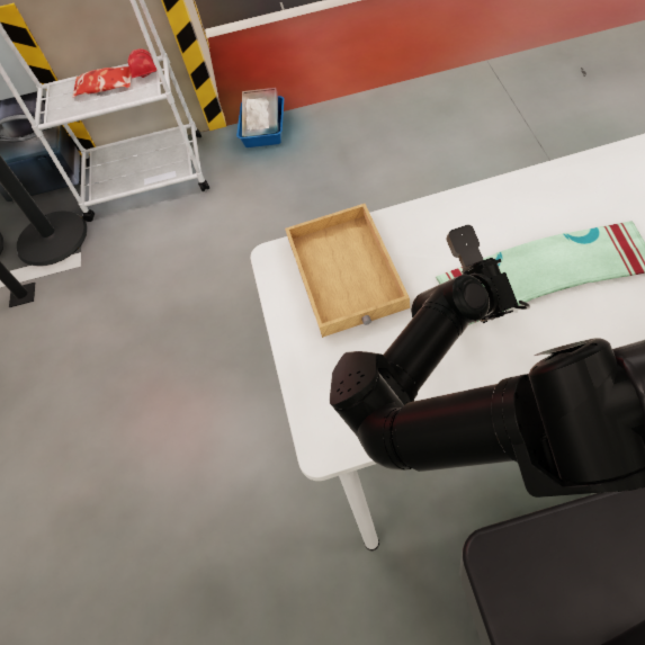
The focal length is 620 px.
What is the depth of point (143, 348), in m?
2.330
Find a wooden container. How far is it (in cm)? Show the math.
Position in the image: (341, 261)
Edges: (304, 284), (389, 255)
Size in pixels = √((389 - 304)² + (284 - 255)²) = 90 px
Physical size ≈ 20.0 cm
Depth = focal length · physical size / size in pixels = 620 · 20.0 / 90 = 137.8 cm
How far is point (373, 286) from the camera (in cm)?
138.4
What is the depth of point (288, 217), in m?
2.646
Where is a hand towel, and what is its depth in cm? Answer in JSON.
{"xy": [567, 254], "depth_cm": 136.8}
